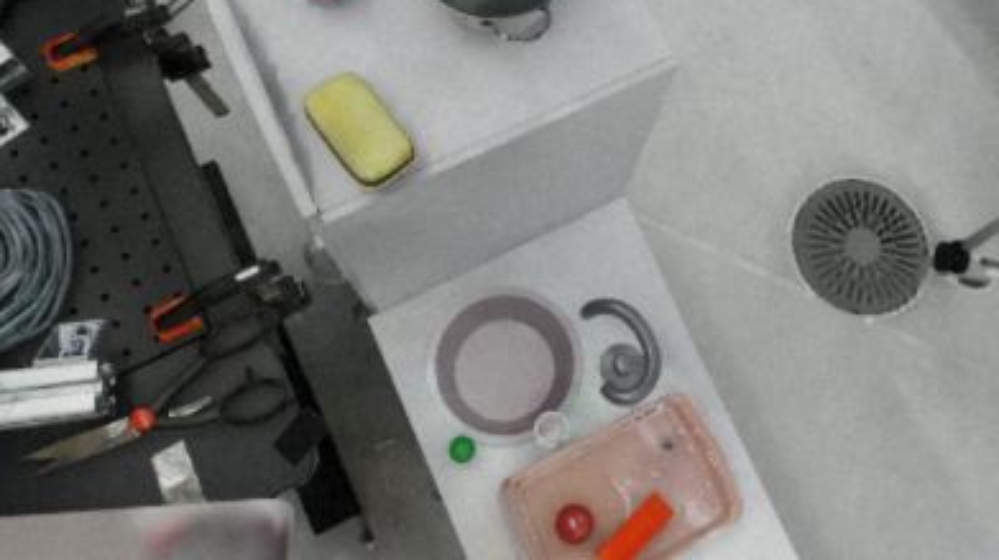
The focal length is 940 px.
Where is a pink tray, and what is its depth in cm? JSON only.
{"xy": [535, 499], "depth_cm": 96.4}
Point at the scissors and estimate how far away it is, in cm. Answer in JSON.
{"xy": [121, 428], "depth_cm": 73.9}
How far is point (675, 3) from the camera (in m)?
1.76
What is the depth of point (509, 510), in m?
0.95
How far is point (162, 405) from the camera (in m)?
0.74
